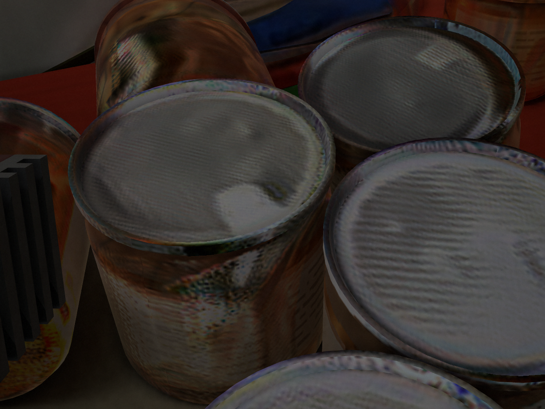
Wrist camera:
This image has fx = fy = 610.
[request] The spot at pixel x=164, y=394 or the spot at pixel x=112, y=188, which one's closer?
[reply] The spot at pixel x=112, y=188.
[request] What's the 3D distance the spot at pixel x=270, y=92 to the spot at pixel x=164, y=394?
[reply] 11.5 cm.
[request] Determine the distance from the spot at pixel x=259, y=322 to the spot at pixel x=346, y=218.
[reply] 4.6 cm.
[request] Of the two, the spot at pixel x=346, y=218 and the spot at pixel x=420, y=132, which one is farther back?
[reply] The spot at pixel x=420, y=132.
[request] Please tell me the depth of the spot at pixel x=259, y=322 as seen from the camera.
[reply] 19.2 cm.
